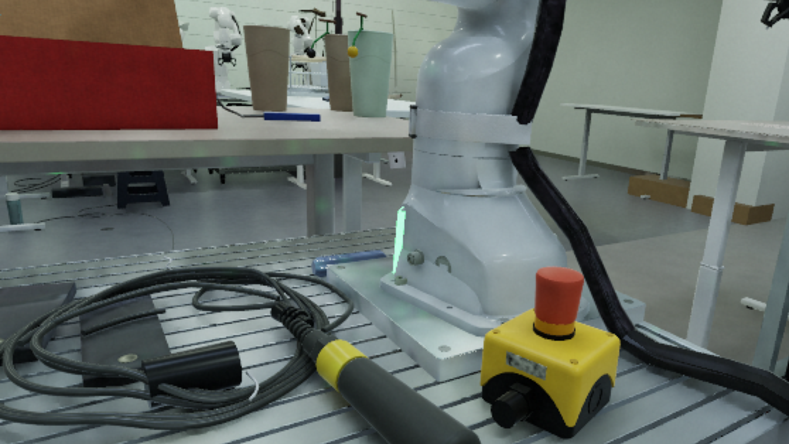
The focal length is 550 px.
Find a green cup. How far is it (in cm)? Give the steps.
Pixel: (362, 85)
Endpoints: (365, 117), (373, 31)
Apparent span = sqrt((373 - 365)^2 + (117 - 31)^2) = 86 px
True span ≈ 15.7 cm
Distance from the camera = focal length * true span / apparent span = 550 * 15.7 / 86 = 100.4 cm
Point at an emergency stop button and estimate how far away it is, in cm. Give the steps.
Pixel: (542, 352)
Endpoints: (539, 428), (562, 267)
Apparent span = sqrt((562 - 539)^2 + (428 - 267)^2) = 163 px
True span ≈ 11.3 cm
Distance from the camera = focal length * true span / apparent span = 550 * 11.3 / 163 = 38.1 cm
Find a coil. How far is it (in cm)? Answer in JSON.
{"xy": [185, 388], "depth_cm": 37.2}
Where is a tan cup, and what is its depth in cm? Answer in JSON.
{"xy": [273, 55], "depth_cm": 105.1}
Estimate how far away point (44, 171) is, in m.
0.769
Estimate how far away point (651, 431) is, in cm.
38.6
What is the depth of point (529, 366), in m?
0.375
